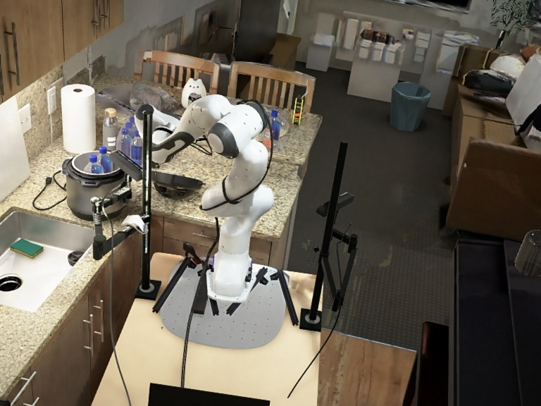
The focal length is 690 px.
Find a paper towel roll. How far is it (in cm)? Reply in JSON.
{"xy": [82, 118], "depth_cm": 308.3}
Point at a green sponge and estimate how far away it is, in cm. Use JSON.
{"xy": [35, 249], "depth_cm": 275.2}
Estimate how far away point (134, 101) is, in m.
3.265
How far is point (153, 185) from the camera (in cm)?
301.6
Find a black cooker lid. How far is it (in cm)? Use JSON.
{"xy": [165, 180], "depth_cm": 281.8}
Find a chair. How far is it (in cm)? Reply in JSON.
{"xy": [185, 60], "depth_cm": 377.0}
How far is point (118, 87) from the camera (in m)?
3.550
